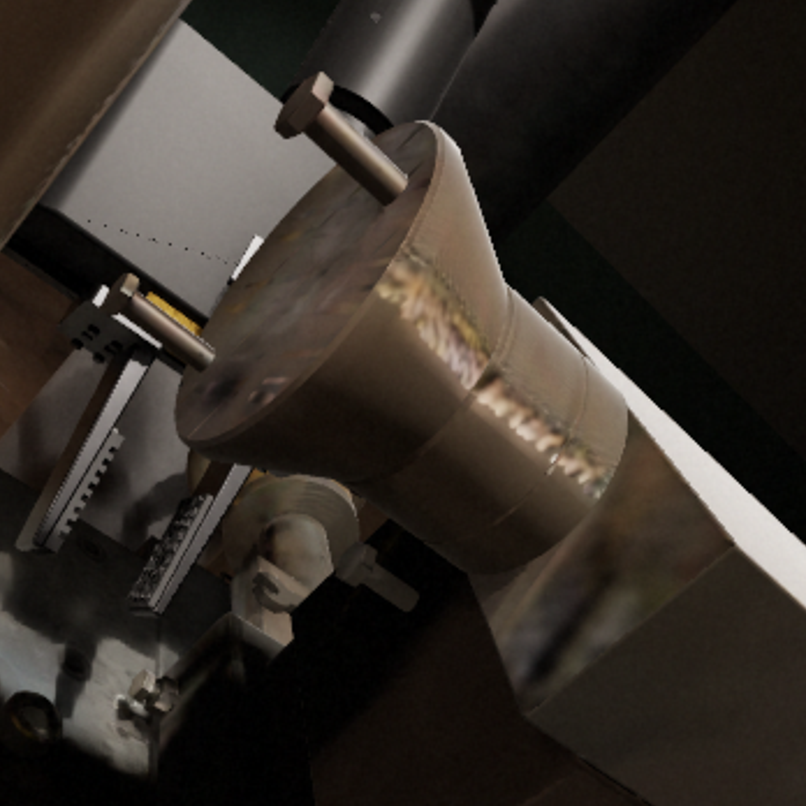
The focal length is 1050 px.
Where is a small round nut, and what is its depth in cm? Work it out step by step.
Position in the image: (31, 735)
Edges: (4, 747), (50, 701)
Size in pixels = √((50 − 4)² + (747 − 701)²) = 65 px
Physical size ≈ 1.9 cm
Depth = focal length × physical size ÷ size in pixels = 1050 × 1.9 ÷ 65 = 30.7 cm
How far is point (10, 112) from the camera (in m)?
0.20
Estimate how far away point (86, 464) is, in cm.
29.4
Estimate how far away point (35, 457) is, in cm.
71.6
